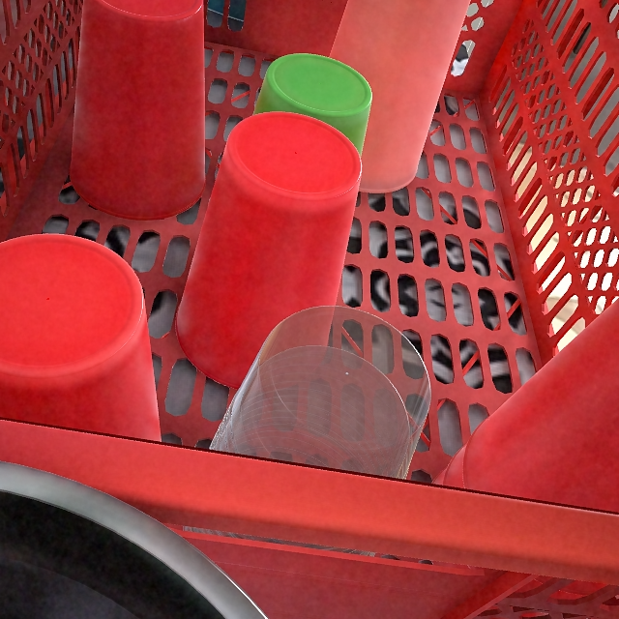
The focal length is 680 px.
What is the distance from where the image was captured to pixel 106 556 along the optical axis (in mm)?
122

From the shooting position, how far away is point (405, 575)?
17.9 centimetres

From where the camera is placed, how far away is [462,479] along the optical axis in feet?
0.851

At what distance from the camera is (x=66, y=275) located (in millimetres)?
196

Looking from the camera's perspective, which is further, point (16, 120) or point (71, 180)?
point (71, 180)

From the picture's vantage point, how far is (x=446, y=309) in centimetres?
37.2

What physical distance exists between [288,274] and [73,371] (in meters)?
0.106

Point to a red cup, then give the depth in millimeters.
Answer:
(224, 321), 286 millimeters

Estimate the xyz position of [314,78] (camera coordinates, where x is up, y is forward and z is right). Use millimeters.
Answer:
(106, 313, 2)

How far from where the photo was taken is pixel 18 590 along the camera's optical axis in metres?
0.140

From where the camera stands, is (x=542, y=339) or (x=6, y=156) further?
(x=542, y=339)

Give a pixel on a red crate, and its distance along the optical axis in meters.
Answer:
(200,493), 0.127 meters

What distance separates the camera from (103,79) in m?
0.314

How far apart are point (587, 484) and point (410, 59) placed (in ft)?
0.802

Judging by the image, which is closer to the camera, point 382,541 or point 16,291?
point 382,541

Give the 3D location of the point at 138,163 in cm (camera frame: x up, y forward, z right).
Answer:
(7.3, 34.1, -8.5)

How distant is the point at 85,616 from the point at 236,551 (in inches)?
1.62

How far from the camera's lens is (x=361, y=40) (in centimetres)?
36.6

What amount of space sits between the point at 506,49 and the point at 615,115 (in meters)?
0.177
